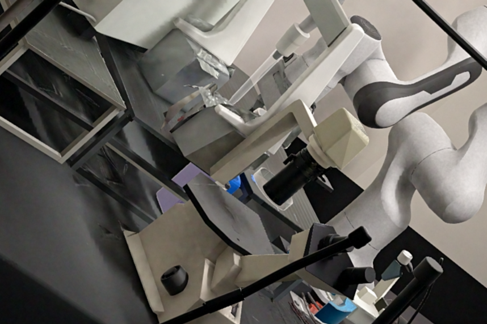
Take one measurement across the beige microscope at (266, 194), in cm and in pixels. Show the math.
Physical size ≈ 44.5 cm
Edge pixels: (133, 260), (363, 148)
Size in the image = √((363 − 133)² + (260 − 148)²) = 256 px
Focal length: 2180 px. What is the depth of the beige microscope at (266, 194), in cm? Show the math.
Depth = focal length × physical size ÷ size in the image = 2180 × 44.5 ÷ 256 = 378.9 cm
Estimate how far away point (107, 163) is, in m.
3.986
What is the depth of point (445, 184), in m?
4.221
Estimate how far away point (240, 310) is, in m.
3.650
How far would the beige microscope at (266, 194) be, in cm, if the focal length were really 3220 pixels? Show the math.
Depth = focal length × physical size ÷ size in the image = 3220 × 44.5 ÷ 256 = 559.7 cm
